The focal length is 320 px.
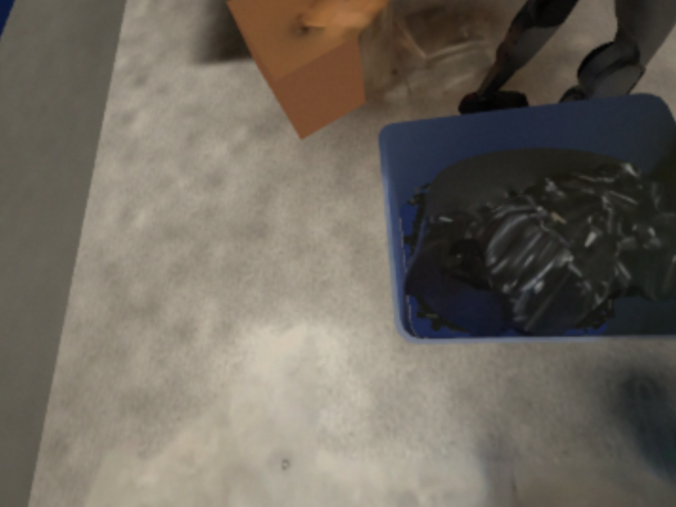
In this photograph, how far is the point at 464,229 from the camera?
0.671m

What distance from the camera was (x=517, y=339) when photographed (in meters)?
0.497

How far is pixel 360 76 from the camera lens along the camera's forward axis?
1.077 metres

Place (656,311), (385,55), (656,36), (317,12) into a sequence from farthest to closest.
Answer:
(385,55) → (317,12) → (656,311) → (656,36)

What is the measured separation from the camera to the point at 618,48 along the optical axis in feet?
1.942

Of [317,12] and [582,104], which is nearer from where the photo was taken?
[582,104]

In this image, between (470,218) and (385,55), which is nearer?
(470,218)

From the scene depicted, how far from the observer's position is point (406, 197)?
919 millimetres

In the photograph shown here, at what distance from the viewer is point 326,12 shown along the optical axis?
1.003m

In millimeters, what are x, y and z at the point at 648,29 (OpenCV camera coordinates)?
(535, -385, 525)

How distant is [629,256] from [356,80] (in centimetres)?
92.3

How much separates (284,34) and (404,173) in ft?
2.036

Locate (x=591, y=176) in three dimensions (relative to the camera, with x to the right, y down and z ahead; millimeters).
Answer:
(487, -147, 590)

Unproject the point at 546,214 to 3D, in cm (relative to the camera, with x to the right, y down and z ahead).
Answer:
(39.5, -7.4, 58.5)

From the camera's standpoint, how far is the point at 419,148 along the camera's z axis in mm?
735

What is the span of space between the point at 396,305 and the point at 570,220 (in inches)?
14.25

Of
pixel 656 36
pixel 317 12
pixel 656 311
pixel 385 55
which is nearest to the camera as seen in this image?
pixel 656 36

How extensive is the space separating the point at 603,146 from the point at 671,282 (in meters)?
0.332

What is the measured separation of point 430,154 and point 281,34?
66.1cm

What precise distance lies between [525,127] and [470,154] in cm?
12.1

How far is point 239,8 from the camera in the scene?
1089mm

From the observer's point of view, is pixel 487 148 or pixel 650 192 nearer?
pixel 650 192

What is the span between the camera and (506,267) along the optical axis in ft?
2.062
